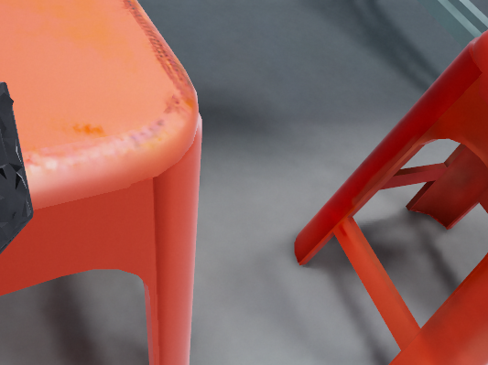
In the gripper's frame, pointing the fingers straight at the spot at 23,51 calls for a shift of 0.169 m left and 0.034 m down.
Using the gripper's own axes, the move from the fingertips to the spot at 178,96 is 0.069 m left, 0.066 m down and 0.267 m forward.
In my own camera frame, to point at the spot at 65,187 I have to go down.
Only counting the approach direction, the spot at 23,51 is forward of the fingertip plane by 0.263 m.
